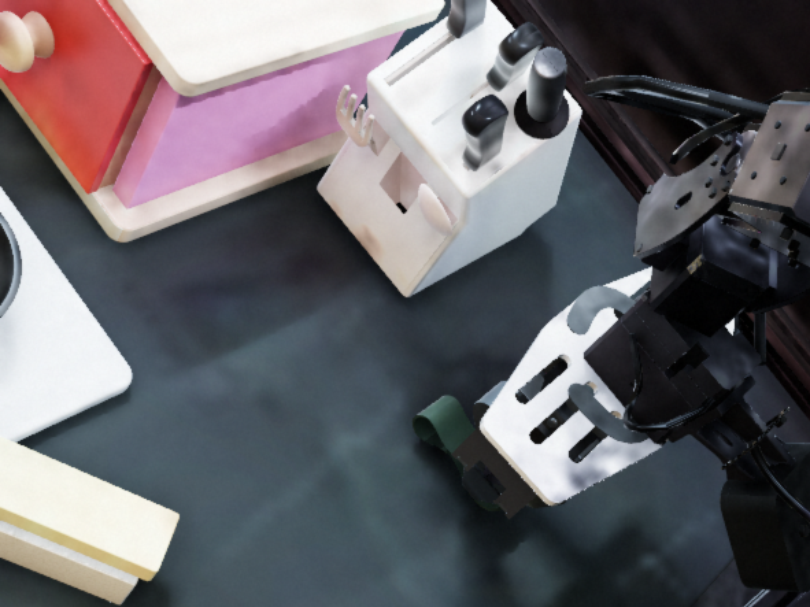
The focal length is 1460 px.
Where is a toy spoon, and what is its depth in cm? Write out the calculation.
Location: (440, 218)
Edges: (419, 189), (447, 235)
Size in the image = sqrt((447 - 419)^2 + (235 - 189)^2) = 54 px
Physical size ≈ 2.4 cm
Distance from the camera = focal length * physical size / size in the image = 1460 * 2.4 / 54 = 64.9 cm
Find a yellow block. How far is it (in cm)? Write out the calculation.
Location: (60, 537)
Edges: (47, 576), (91, 475)
Size in the image = sqrt((91 - 47)^2 + (576 - 475)^2) = 110 px
Physical size ≈ 4.3 cm
Distance from the camera = focal length * physical size / size in the image = 1460 * 4.3 / 110 = 57.1 cm
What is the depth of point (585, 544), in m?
0.69
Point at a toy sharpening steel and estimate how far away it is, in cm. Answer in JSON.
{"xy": [536, 118], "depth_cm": 61.6}
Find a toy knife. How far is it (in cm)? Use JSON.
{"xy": [479, 139], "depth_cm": 57.8}
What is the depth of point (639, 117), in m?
0.84
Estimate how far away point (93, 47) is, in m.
0.58
